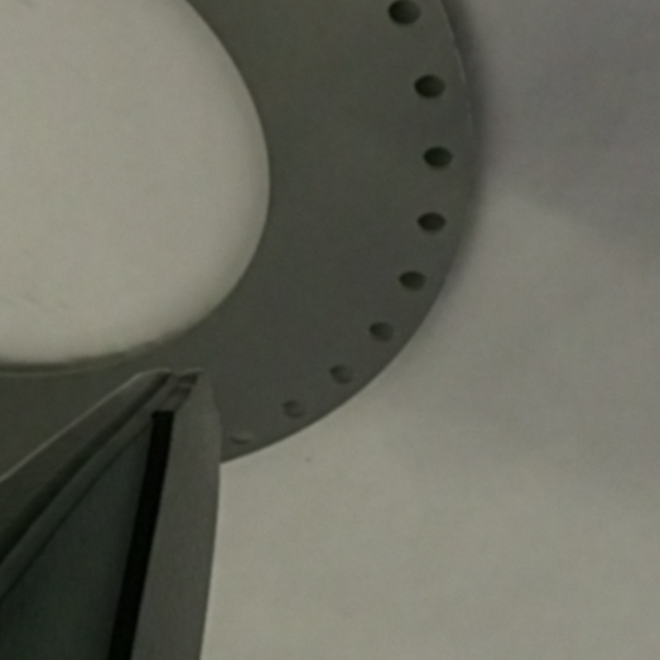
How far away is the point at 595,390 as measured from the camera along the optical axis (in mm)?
224

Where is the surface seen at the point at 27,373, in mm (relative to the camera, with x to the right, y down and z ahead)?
(-47, 7, 224)

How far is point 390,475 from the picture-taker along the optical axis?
0.242 meters

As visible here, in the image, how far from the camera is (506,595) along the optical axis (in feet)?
0.871

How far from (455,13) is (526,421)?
0.258ft

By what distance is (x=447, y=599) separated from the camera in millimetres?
267

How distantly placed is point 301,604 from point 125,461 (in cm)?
15.3

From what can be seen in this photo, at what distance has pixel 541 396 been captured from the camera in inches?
8.87

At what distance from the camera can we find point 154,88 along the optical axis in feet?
0.616

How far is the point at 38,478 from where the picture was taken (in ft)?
0.377

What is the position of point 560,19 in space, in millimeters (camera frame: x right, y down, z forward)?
(29, -39, 176)

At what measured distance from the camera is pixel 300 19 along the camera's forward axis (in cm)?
17.4

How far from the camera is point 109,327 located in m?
0.220

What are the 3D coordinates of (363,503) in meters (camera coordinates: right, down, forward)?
(0.006, 0.031, 0.248)
